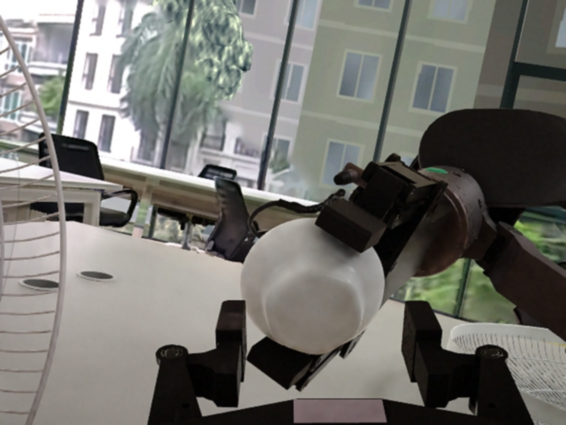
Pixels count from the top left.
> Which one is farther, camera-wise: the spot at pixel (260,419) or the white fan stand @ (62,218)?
the white fan stand @ (62,218)
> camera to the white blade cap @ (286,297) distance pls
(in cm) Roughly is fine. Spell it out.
twenty centimetres
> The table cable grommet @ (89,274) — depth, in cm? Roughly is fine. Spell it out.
one hundred five centimetres
